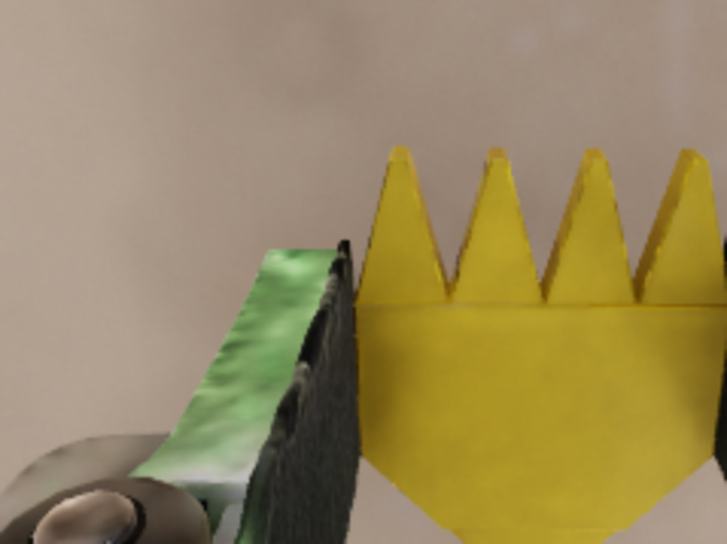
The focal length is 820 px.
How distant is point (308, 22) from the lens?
0.496 ft

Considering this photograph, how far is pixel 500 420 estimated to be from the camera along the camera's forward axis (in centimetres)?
8.7

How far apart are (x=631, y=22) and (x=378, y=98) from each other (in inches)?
1.92

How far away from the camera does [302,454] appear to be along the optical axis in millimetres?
62

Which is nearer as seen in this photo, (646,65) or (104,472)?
(104,472)

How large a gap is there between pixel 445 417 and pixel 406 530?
4.68 inches

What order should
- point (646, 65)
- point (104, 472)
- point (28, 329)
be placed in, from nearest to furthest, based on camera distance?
point (104, 472) < point (646, 65) < point (28, 329)

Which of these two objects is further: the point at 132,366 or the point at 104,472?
the point at 132,366

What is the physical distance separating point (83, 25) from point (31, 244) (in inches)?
1.86

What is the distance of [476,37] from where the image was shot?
14.8 cm

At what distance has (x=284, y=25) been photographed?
15.2cm

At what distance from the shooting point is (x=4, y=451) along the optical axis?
0.201 m

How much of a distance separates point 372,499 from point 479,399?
4.57 inches

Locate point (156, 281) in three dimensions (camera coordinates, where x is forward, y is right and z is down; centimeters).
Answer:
(17.8, -4.2, 0.2)

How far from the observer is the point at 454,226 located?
164 millimetres

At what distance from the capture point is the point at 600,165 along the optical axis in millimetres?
75

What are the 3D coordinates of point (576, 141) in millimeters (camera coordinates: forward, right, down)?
(153, 41, -25)

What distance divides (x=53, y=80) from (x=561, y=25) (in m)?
0.096

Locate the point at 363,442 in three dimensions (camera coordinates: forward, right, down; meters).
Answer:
(0.090, 0.000, 0.018)

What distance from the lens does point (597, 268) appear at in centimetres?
7.9

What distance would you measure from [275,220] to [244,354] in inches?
4.03

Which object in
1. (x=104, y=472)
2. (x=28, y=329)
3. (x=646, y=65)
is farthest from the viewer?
(x=28, y=329)
